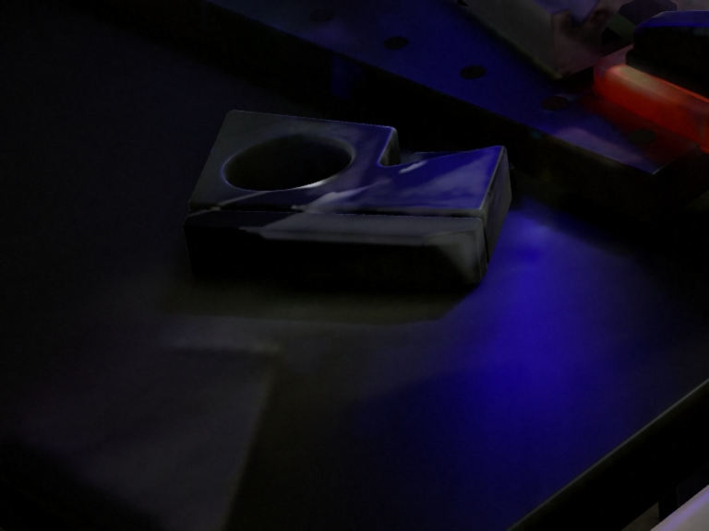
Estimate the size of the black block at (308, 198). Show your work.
Physical size ≈ 6.7 cm
Opposite edges: (193, 191), (507, 212)
Size in pixels = sqrt((507 - 193)^2 + (212 - 191)^2) = 315 px
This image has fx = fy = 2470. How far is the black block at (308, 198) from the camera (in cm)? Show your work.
Distance = focal length * physical size / size in pixels = 2470 * 6.7 / 315 = 52.5 cm
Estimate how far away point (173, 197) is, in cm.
55.5
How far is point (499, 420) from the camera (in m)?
0.471
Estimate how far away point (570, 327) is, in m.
0.494
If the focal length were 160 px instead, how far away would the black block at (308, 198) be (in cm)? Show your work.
Distance = focal length * physical size / size in pixels = 160 * 6.7 / 315 = 3.4 cm
